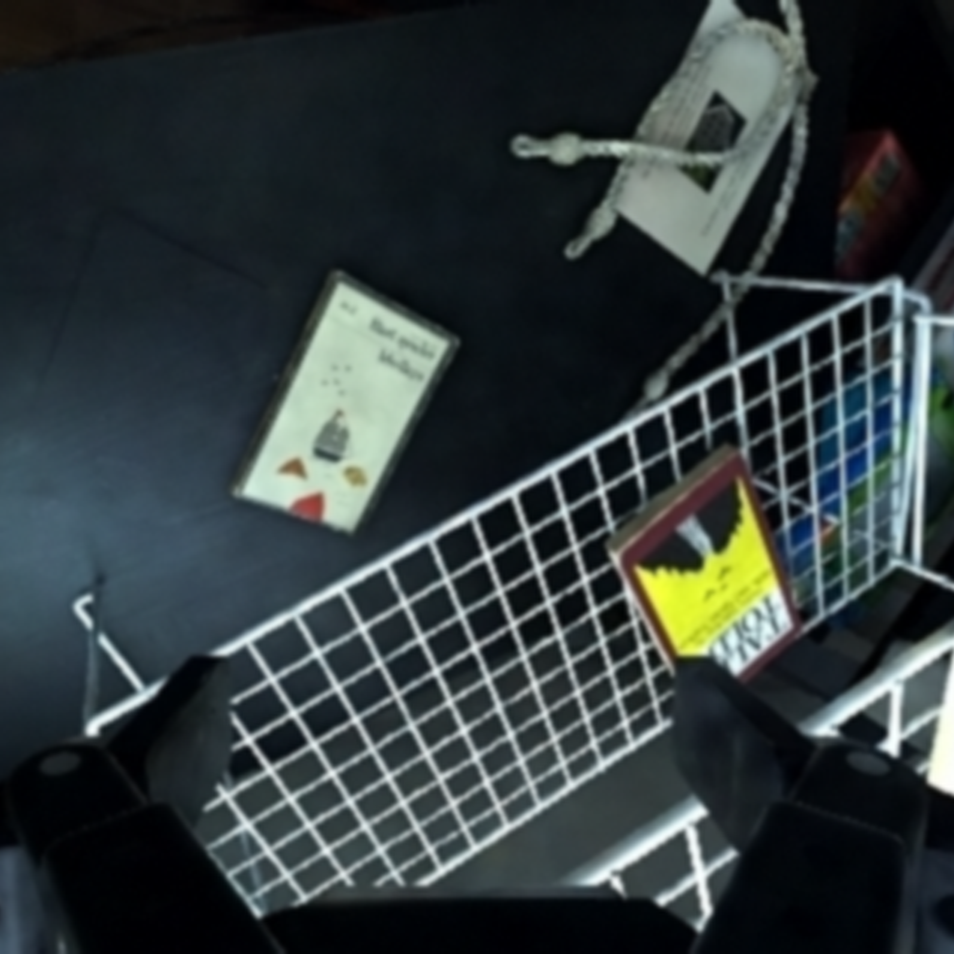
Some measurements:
The white wire shelf at column 627, row 848 is positioned to the gripper's right.
The spot at pixel column 117, row 234 is positioned to the gripper's left.
The beige book at column 400, row 359 is positioned to the gripper's left.
The white wire shelf rack at column 889, row 284 is positioned to the gripper's right.
The book at column 716, row 529 is positioned to the gripper's right.
The spot at pixel column 469, row 305 is positioned to the gripper's right.
The along-axis distance from the fingertips to the white wire shelf rack at column 889, row 284 works out to 30.2 centimeters.
Looking through the camera, the book at column 716, row 529 is about 41.7 centimeters away.
